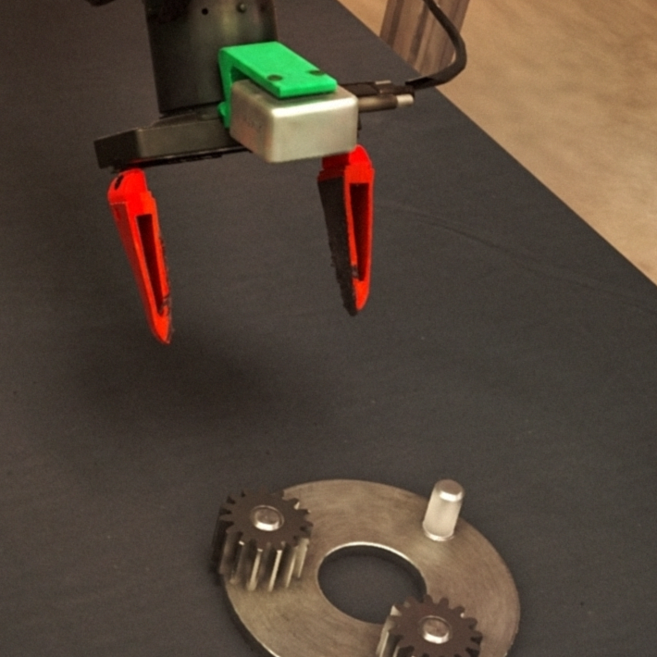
In the real scene, the point at (517, 378) and the point at (83, 328) are separated by 22.8 cm, point to point.
The z-distance from the camera to the point at (392, 45) is 219.5 cm.
The z-distance from the camera to the point at (83, 328) is 107.8 cm.
The Euclidean distance from the point at (578, 255) to the point at (634, 451) measures 16.8 cm.
